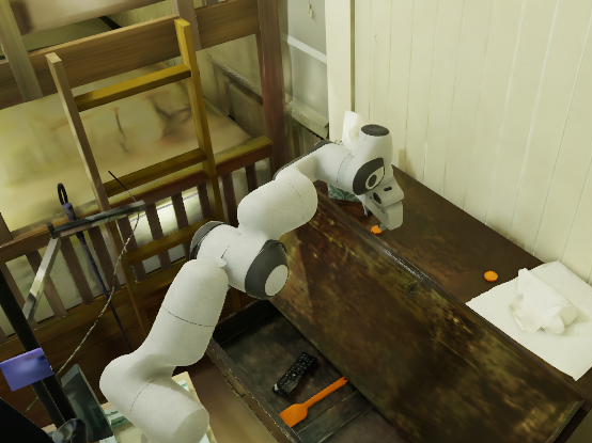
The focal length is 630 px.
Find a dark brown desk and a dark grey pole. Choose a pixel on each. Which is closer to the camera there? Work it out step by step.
Dark brown desk: pixel (485, 430), depth ≈ 142.3 cm
Dark grey pole: pixel (98, 277), depth ≈ 214.3 cm
Compare the depths: 142.3 < 214.3
Closer: dark brown desk
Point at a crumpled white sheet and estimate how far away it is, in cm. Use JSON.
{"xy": [528, 311], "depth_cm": 149.6}
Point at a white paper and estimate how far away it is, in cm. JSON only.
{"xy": [562, 349], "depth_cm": 141.8}
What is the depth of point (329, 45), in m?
1.95
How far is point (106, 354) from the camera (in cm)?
243.5
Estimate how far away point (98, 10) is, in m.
1.77
